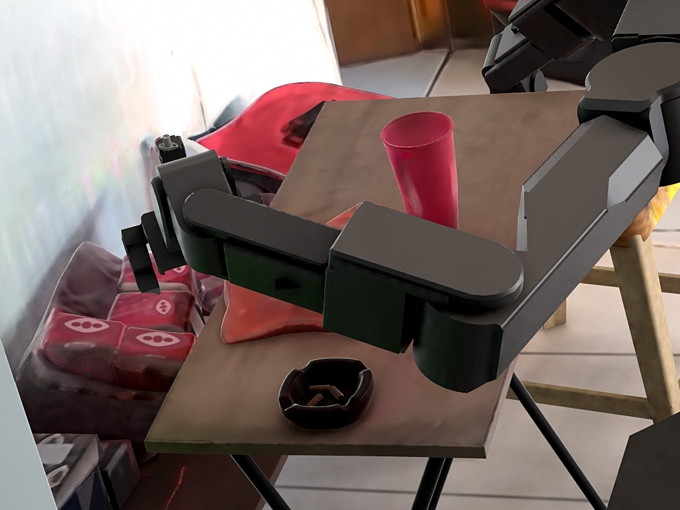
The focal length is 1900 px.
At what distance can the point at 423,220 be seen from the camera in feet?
5.564

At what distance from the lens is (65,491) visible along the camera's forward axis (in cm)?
241.3

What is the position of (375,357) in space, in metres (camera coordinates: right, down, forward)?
(0.040, 0.116, 2.171)

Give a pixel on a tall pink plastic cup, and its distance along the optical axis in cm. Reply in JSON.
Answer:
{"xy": [412, 147], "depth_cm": 223.1}

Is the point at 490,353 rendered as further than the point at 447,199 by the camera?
No

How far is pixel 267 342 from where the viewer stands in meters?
2.238

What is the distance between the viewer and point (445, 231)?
5.530 ft

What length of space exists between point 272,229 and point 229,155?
1353mm

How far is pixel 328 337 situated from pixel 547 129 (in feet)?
1.690

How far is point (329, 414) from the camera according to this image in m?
2.048

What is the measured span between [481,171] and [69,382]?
0.612 m

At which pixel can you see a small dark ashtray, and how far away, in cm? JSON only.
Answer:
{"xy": [329, 418], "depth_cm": 205.1}

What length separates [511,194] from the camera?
2.426 meters

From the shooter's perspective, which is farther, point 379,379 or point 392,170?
point 392,170

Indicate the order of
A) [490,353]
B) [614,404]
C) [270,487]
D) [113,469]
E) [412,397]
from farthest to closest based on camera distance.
[614,404] → [113,469] → [270,487] → [412,397] → [490,353]

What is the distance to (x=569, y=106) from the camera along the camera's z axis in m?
2.601

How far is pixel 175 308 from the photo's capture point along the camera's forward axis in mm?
2665

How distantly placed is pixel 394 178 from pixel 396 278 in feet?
2.891

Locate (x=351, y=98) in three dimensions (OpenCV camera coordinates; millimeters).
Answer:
(19, -260, 3167)
